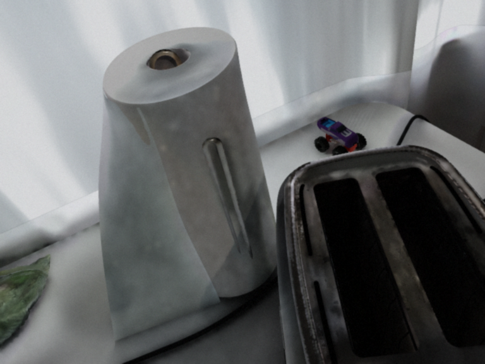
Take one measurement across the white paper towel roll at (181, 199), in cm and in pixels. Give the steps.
Actual size ≈ 30.3 cm
Opposite edges: (155, 34), (199, 309)
Apparent size = sqrt((199 - 155)^2 + (309 - 34)^2) = 278 px
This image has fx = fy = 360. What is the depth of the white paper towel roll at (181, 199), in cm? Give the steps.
Depth = focal length * actual size / apparent size = 360 * 30.3 / 278 = 39.2 cm
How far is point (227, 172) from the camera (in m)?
0.298
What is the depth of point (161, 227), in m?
0.343
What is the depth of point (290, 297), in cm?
22.9
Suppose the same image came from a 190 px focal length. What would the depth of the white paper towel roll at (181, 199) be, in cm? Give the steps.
Depth = focal length * actual size / apparent size = 190 * 30.3 / 278 = 20.7 cm
